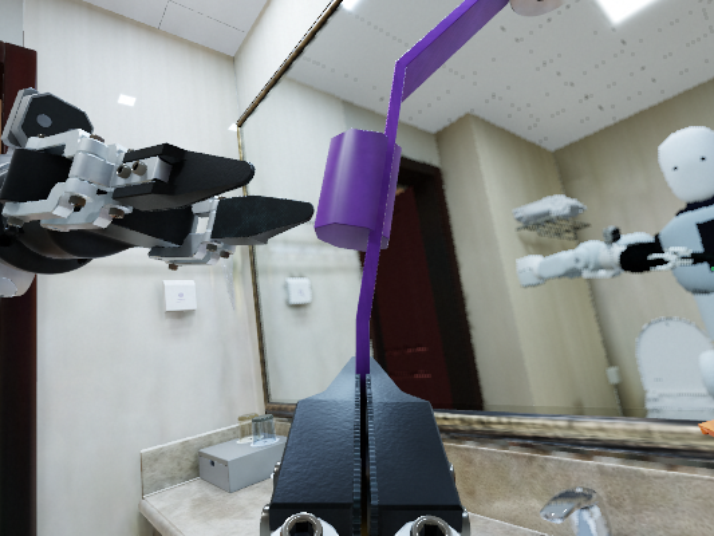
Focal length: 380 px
Of the faucet at (588,517) and the point at (66,161), the camera is closer to the point at (66,161).
In the real scene, the cup at (263,434) and the faucet at (588,517) are separated by 91.4 cm, point to point.
From where the picture was taken, the cup at (263,434) is about 116.7 cm away.
The grey box at (244,466) lies at roughly 108.0 cm from the camera.
Along the camera's viewing axis, the point at (710,241) is 46.4 cm out.
